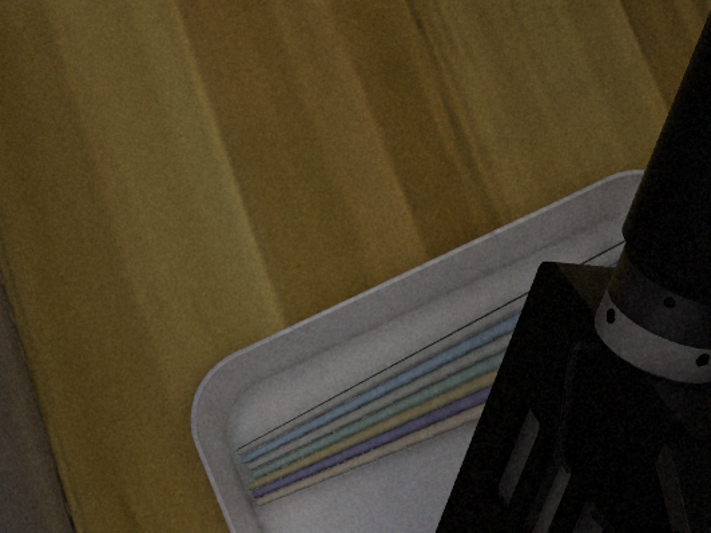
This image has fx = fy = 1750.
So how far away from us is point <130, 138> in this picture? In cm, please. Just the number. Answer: 98.3
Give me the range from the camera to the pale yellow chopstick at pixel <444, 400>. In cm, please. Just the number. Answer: 90.2
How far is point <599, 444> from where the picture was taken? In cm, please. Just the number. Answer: 56.1
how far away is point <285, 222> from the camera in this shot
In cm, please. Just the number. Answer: 95.3
